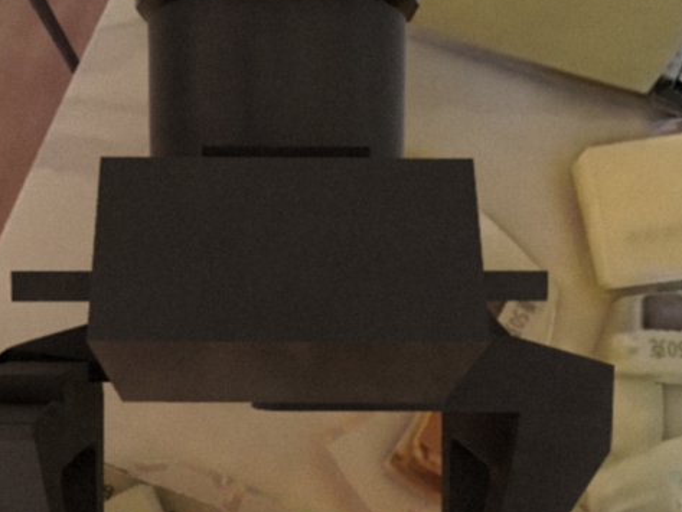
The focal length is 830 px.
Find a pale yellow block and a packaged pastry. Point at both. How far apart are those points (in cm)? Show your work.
Pale yellow block: pixel (665, 232), depth ≈ 62.2 cm
Packaged pastry: pixel (672, 343), depth ≈ 59.9 cm
Gap in the image plane ≈ 8.4 cm
Depth gap = 62.2 - 59.9 = 2.3 cm
Distance = √(gap in the image plane² + depth gap²) = √(8.4² + 2.3²) = 8.7 cm
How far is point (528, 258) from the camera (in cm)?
63.2
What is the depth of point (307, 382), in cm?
10.0
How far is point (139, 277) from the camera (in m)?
0.088
